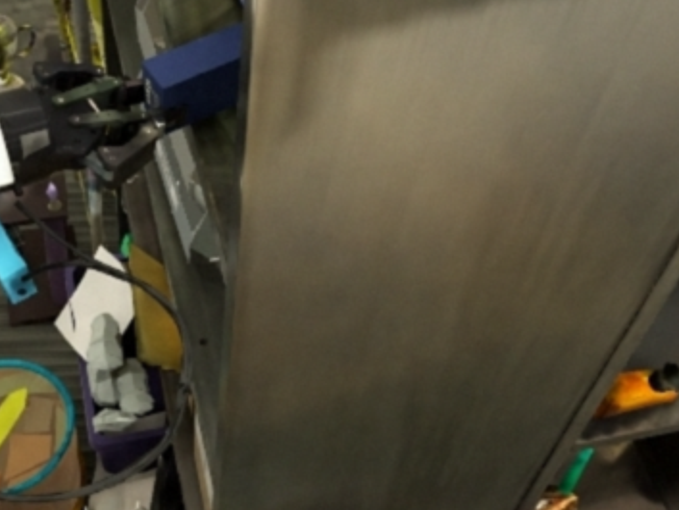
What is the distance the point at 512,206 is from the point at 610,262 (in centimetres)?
14.8

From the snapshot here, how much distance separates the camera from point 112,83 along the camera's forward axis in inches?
33.94

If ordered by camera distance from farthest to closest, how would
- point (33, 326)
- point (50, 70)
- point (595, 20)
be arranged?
point (33, 326) > point (50, 70) > point (595, 20)

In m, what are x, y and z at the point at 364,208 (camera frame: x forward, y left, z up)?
(0.742, -0.017, 0.032)

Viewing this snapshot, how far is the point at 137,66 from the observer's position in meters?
1.480

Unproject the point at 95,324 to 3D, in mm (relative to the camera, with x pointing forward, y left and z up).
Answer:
(1734, 402, -114)

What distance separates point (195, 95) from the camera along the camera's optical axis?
874 millimetres

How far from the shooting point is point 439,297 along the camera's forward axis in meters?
0.865

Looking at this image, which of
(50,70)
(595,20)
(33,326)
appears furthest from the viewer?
(33,326)

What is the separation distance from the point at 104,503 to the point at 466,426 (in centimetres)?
96.6

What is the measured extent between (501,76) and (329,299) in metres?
0.237

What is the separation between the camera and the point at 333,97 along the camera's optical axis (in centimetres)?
64.3

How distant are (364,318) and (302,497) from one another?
33.3 centimetres

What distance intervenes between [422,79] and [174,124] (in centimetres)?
29.4

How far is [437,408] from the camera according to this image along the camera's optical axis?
1.031 m

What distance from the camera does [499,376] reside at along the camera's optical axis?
1009 mm

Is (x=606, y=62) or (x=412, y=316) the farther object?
(x=412, y=316)

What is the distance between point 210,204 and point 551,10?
0.335 m

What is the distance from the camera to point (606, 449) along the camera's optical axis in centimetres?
162.0

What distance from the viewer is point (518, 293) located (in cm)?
89.3

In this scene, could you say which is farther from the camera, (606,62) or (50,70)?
(50,70)

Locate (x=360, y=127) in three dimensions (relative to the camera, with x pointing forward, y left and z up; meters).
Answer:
(0.672, -0.013, 0.080)

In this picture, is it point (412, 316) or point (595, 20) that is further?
point (412, 316)
